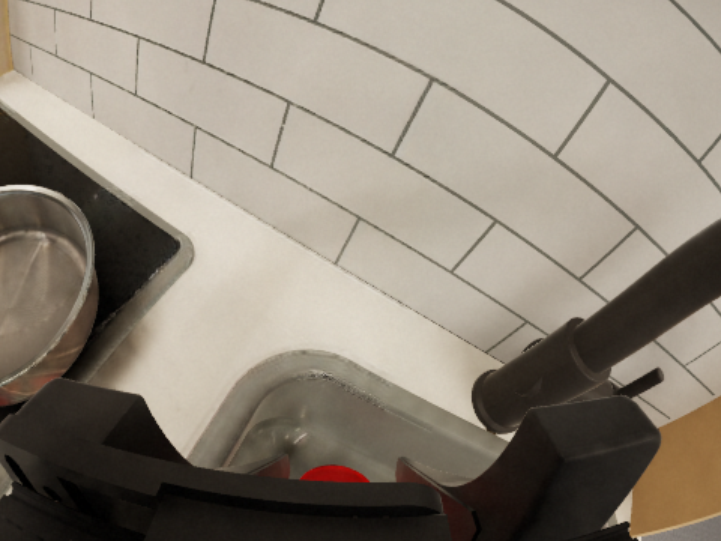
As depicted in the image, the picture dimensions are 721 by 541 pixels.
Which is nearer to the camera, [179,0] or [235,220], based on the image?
[179,0]

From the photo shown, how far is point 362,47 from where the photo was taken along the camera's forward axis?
0.119 m

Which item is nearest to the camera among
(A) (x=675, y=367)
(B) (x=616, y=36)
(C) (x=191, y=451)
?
(B) (x=616, y=36)

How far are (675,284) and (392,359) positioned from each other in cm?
12.8

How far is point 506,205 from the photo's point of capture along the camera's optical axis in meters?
0.140

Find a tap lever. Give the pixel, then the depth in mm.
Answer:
(658, 374), 126 mm

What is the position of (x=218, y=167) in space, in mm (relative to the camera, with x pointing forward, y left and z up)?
(184, 76, 55)

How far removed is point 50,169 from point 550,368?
0.906ft

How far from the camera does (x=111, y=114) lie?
0.186 meters

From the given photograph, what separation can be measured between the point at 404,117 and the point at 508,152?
4.1 cm

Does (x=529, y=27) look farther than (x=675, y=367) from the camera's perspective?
No

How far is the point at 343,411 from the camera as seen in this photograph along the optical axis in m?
0.172

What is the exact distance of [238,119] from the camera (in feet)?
0.521

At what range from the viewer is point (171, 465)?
0.032 m

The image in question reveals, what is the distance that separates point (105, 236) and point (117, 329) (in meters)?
0.051

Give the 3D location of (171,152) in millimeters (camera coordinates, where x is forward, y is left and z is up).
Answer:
(189, 109, 68)

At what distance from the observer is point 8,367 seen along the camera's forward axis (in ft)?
0.314

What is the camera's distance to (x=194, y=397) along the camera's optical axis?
0.131m
